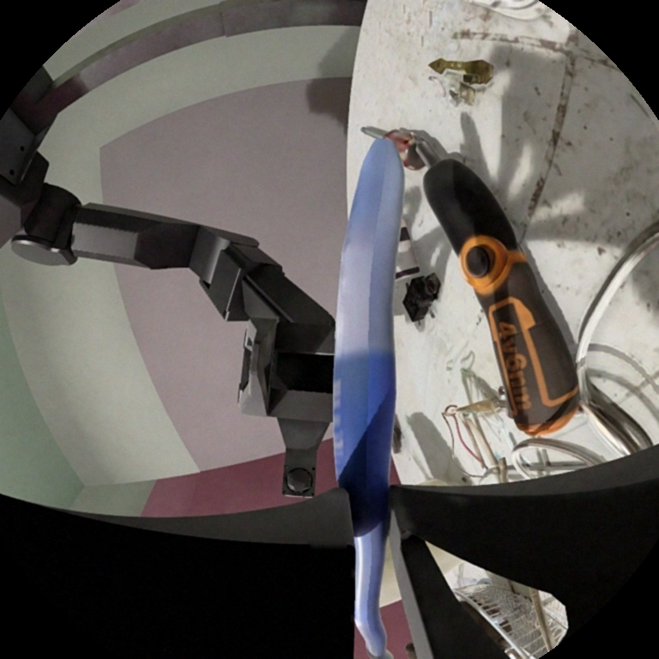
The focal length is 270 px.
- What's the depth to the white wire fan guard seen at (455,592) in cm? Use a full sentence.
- Looking through the camera, the white wire fan guard seen at (455,592) is about 19.3 cm away.
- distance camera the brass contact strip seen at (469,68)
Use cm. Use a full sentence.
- The brass contact strip seen at (469,68) sits 9.1 cm from the camera.
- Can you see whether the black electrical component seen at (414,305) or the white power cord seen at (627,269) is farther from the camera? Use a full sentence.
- From the camera's viewpoint, the farther of the black electrical component seen at (414,305) and the white power cord seen at (627,269) is the black electrical component.
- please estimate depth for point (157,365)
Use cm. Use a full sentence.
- Looking through the camera, point (157,365) is about 117.8 cm away.
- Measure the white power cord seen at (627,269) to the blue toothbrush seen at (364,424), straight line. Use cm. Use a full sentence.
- The white power cord seen at (627,269) and the blue toothbrush seen at (364,424) sit about 13.0 cm from each other.
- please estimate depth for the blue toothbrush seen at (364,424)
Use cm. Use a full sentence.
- Seen from the camera, the blue toothbrush seen at (364,424) lies at a depth of 5.5 cm.
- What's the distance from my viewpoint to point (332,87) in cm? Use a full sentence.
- The distance between the camera and point (332,87) comes out to 105.3 cm.
